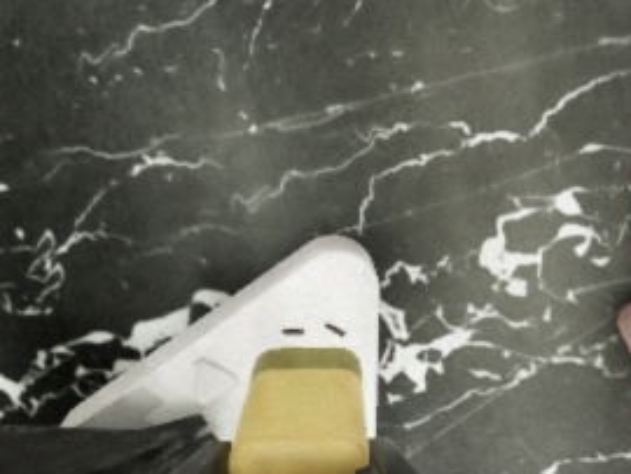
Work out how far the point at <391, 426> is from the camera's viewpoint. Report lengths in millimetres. In camera coordinates, the point at <391, 426> has a depth of 255 millimetres.
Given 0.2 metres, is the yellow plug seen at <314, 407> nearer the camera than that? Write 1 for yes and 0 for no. 1
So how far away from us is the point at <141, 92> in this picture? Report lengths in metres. Seen from the camera, the point at <141, 92> lies at a depth of 0.252 metres.
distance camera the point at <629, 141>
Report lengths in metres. From the viewpoint of this photo, the point at <629, 141> is 0.228 metres away.
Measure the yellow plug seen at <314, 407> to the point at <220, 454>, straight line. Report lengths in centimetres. Going straight from the yellow plug seen at <314, 407> to the point at <220, 454> covers 2.0 centimetres.
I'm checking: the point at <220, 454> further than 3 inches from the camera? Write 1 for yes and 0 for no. 1
